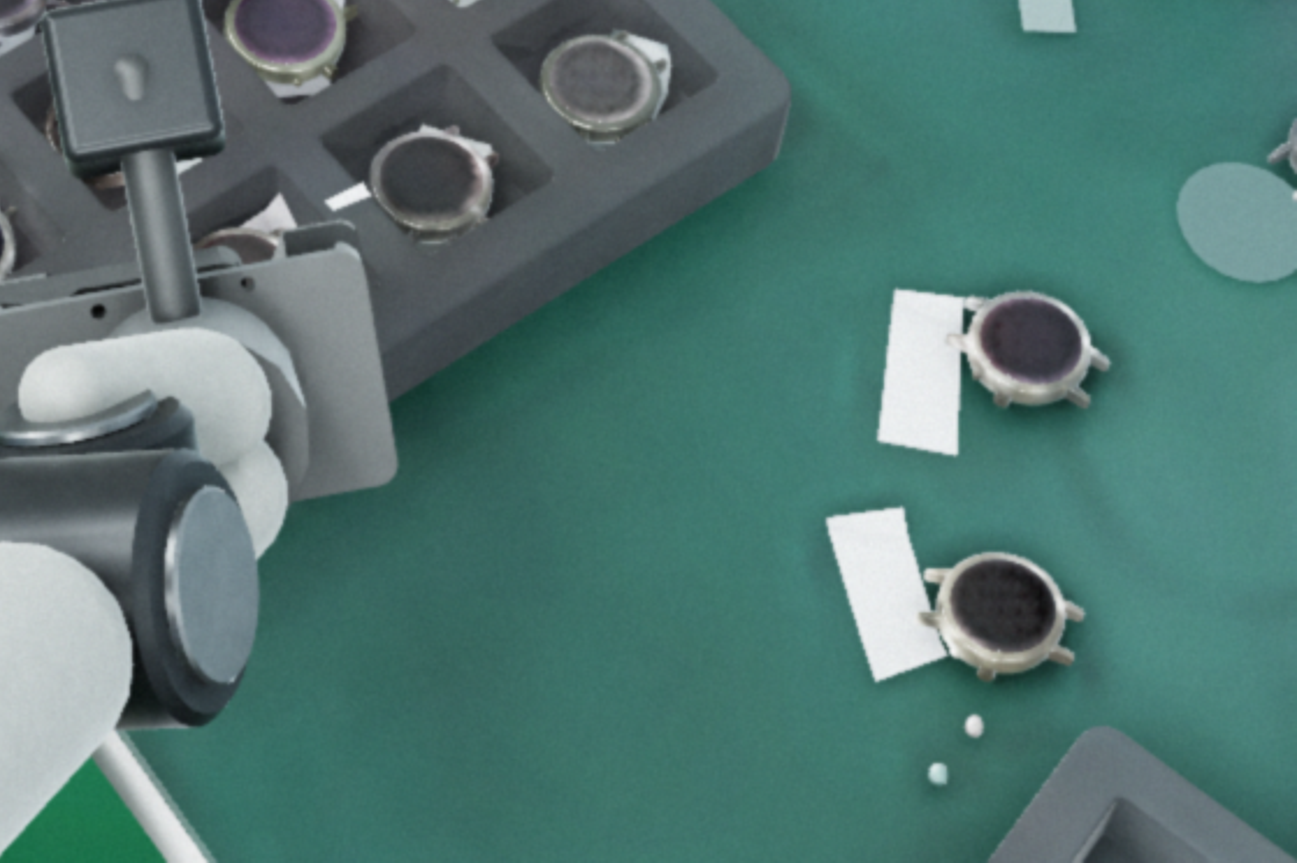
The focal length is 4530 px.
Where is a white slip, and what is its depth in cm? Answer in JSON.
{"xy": [922, 409], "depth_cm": 147.5}
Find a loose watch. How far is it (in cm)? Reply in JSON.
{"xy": [1026, 330], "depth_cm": 148.1}
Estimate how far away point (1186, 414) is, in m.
1.486
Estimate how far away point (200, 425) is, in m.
1.123
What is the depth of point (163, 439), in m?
1.084
